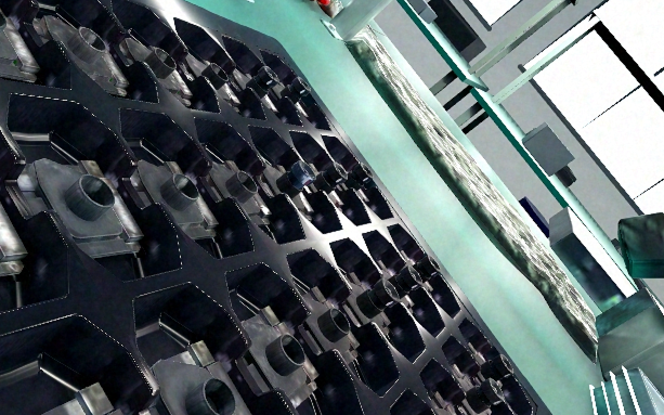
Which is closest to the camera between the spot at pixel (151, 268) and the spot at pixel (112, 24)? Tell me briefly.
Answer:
Going with the spot at pixel (151, 268).
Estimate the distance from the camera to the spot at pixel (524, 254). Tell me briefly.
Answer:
Depth: 84.6cm.
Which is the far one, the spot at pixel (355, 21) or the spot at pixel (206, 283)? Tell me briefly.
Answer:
The spot at pixel (355, 21), by depth.
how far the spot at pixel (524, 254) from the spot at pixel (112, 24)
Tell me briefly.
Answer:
Looks like 67.1cm.
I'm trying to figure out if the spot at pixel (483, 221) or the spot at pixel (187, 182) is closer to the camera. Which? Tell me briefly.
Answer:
the spot at pixel (187, 182)
